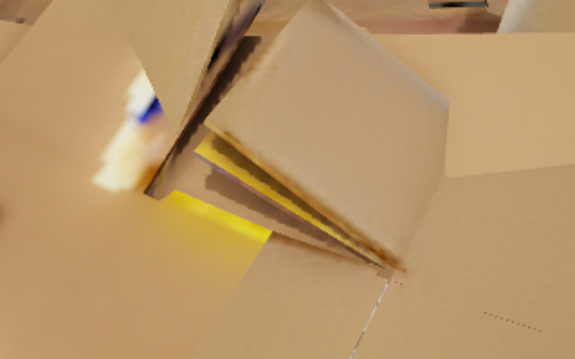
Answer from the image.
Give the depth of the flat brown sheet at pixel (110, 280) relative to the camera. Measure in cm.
21.3 centimeters
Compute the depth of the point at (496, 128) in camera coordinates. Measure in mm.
252 millimeters
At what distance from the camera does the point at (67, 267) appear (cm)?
21.5 centimeters
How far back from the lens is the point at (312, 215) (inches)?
8.7 inches
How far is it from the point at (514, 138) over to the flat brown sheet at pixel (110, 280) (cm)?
16.0 centimeters
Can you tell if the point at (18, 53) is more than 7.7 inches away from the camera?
yes
